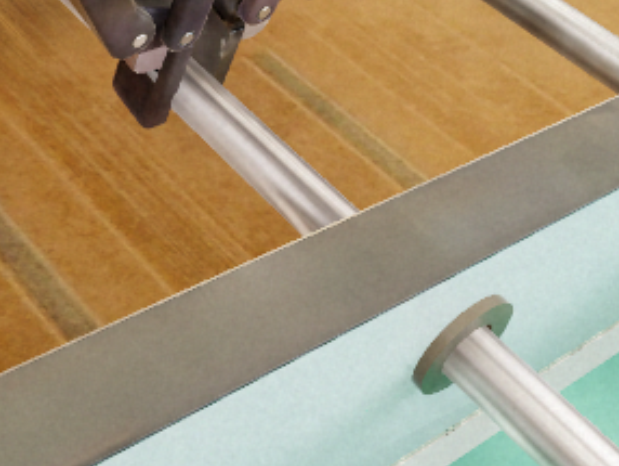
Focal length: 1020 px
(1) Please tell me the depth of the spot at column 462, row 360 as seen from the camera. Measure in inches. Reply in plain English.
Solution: Roughly 10.1 inches from the viewpoint.
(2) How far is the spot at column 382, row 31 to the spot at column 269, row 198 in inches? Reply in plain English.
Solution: I get 67.2 inches.
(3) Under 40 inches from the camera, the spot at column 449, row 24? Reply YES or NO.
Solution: NO
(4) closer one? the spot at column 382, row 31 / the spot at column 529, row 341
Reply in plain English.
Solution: The spot at column 529, row 341, it seems.
